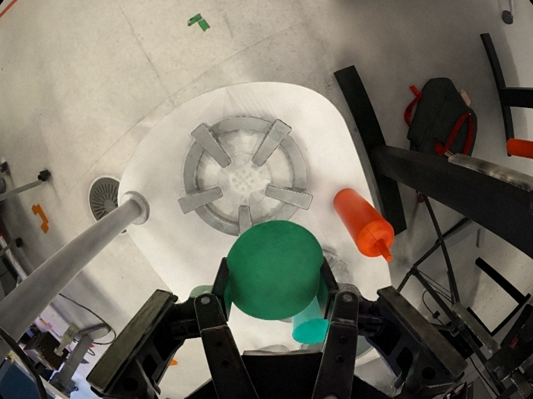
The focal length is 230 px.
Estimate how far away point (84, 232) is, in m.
0.157
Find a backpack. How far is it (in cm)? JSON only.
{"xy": [443, 132], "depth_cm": 57.6}
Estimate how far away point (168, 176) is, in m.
0.241
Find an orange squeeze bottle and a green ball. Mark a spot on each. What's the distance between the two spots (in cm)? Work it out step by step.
Orange squeeze bottle: pixel (350, 208), depth ~ 20.7 cm
Green ball: pixel (271, 260), depth ~ 11.6 cm
Offset in the image plane ~ 8.0 cm
Depth offset = 20.7 - 11.6 = 9.1 cm
Distance = sqrt(offset in the image plane**2 + depth offset**2) = sqrt(8.0**2 + 9.1**2) = 12.1 cm
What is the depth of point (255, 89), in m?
0.212
